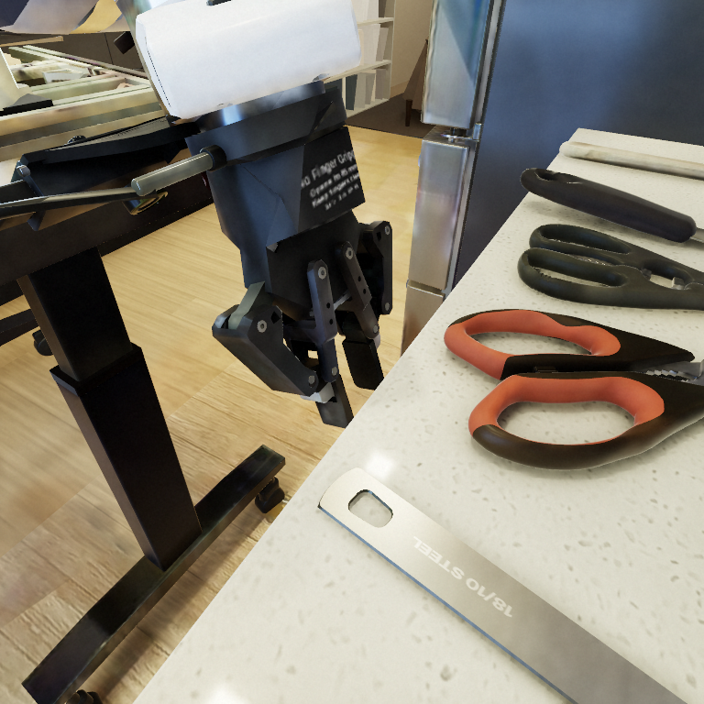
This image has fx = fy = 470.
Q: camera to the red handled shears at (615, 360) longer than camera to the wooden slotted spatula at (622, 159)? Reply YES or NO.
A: NO
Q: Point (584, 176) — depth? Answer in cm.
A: approximately 43.5 cm
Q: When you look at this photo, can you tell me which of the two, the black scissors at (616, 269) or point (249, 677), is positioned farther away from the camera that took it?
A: the black scissors at (616, 269)
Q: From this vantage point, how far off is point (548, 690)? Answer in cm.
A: approximately 12.8 cm
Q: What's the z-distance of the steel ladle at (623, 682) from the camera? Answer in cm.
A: approximately 12.6 cm
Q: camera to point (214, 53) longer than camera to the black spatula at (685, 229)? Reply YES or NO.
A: NO
